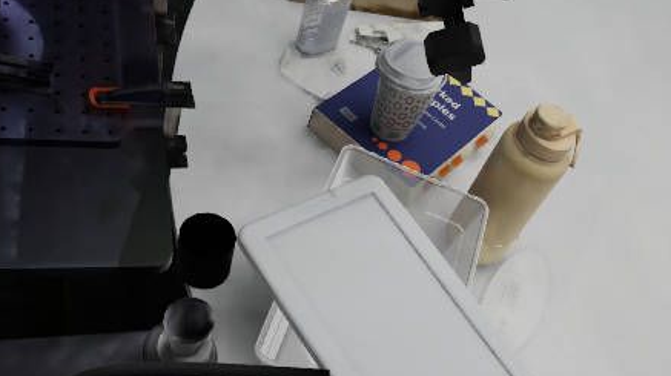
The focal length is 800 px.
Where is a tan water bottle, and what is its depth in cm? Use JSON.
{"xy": [530, 178], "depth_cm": 95.8}
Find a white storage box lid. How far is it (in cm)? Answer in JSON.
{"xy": [370, 336], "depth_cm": 85.7}
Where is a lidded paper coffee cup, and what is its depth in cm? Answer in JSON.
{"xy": [393, 125], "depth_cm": 108.4}
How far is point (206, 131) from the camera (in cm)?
108.5
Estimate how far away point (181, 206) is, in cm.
101.0
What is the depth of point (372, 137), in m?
1.113
